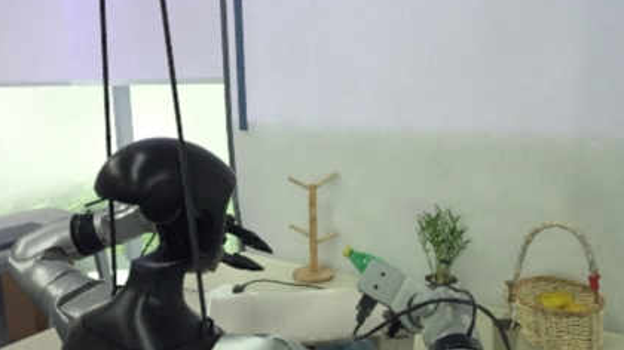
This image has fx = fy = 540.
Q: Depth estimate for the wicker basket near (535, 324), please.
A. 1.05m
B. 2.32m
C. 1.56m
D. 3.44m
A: A.
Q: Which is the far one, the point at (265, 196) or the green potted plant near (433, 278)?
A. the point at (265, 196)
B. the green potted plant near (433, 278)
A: A.
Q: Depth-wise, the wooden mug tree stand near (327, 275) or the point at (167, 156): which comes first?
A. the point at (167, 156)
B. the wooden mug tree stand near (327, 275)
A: A.
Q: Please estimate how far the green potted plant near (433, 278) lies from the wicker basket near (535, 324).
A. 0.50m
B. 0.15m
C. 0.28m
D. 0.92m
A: C.
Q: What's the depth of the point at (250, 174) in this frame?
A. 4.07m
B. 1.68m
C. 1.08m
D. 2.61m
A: B.
